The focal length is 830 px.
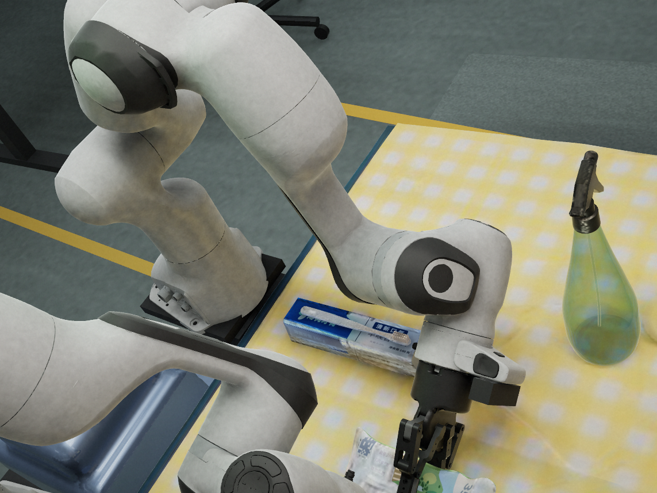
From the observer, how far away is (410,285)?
36.27 inches

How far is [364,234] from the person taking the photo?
39.90 inches

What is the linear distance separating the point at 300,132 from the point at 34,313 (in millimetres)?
303

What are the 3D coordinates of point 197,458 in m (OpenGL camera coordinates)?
(-0.132, -0.214, -0.841)

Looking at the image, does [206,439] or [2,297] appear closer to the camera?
[2,297]

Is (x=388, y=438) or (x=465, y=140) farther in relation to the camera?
(x=465, y=140)

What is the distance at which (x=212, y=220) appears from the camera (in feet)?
4.14

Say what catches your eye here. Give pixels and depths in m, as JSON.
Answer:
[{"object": "green spray bottle", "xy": [598, 282], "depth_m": 0.996}, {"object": "toothbrush", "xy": [304, 309], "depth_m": 1.269}]

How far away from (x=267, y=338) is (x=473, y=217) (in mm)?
385

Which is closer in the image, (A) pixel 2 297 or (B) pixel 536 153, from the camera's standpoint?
(A) pixel 2 297

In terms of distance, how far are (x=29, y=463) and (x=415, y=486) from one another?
2.382 feet

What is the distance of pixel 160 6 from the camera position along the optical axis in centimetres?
82.6

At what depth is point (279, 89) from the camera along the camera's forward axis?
2.652ft

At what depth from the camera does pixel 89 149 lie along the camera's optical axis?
1110 mm

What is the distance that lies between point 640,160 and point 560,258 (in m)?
0.23

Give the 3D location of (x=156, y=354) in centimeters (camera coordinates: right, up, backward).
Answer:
(-15.8, -9.9, -76.6)

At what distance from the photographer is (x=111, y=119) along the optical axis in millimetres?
1023

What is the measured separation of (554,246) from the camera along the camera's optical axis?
1.26 metres
